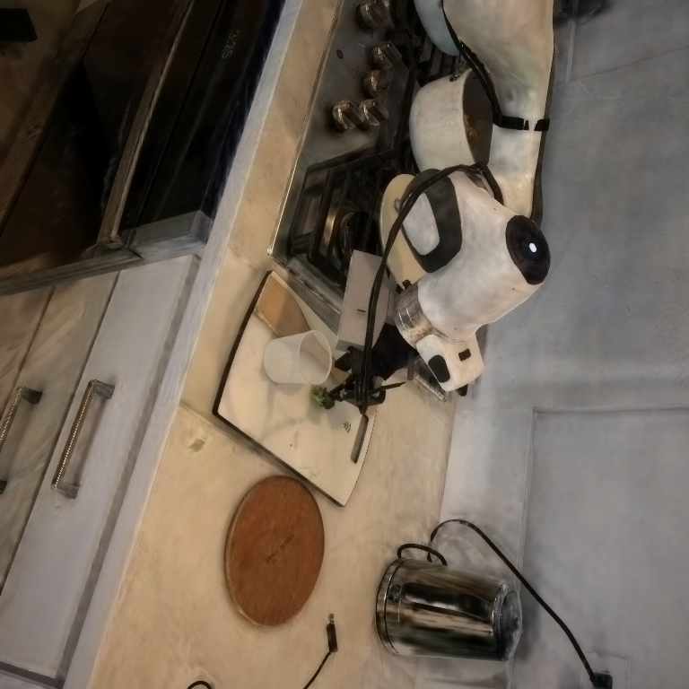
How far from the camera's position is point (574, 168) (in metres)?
1.461

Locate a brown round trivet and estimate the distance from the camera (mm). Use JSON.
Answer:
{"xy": [280, 554], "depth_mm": 929}

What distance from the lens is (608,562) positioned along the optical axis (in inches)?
43.92

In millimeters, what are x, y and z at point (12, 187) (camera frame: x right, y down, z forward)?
(-652, -307, 1425)

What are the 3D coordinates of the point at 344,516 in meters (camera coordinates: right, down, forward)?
(-0.001, 0.250, 1.057)

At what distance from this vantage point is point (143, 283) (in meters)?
1.008

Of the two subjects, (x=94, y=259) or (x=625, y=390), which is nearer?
(x=94, y=259)

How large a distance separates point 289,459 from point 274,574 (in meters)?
0.145

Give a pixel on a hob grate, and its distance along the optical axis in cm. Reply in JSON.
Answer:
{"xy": [300, 246], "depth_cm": 98.9}

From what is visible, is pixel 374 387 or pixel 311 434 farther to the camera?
pixel 311 434

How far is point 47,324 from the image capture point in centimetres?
111.4

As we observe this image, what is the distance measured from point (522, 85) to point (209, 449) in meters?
0.539

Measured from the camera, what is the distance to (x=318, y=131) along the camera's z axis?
107.1 cm

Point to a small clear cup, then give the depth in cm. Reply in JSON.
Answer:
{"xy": [304, 350], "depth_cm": 95.9}

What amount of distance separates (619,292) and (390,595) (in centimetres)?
65.4

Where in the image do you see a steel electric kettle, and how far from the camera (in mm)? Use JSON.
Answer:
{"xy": [418, 627], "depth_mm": 1061}

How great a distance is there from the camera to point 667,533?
108.7 centimetres

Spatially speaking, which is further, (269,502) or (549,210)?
(549,210)

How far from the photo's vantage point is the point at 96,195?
119.4 cm

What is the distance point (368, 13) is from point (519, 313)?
59.7cm

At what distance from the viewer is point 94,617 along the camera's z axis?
2.435 ft
